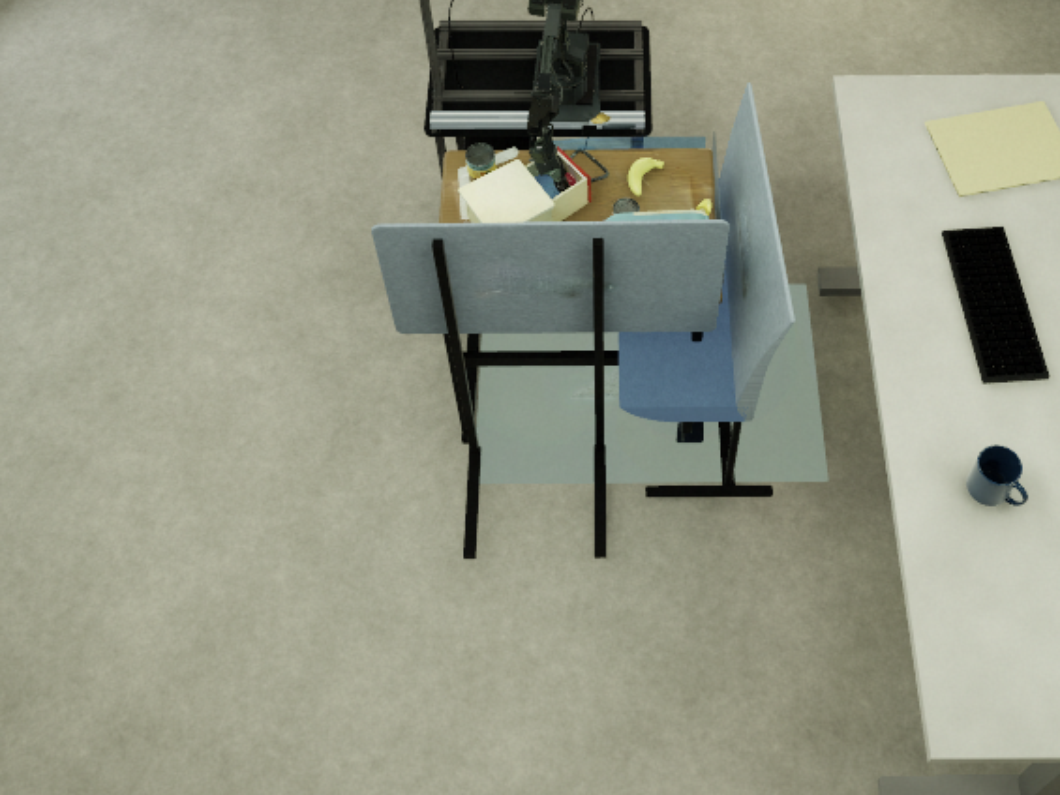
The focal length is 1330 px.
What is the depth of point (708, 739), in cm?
288.3
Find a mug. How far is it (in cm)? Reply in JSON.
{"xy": [1000, 477], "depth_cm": 244.3}
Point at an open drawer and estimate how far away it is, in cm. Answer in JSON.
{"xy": [563, 205], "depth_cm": 282.2}
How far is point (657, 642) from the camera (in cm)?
300.6
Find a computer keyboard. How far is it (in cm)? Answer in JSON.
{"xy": [982, 278], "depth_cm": 267.8}
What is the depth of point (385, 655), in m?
2.990
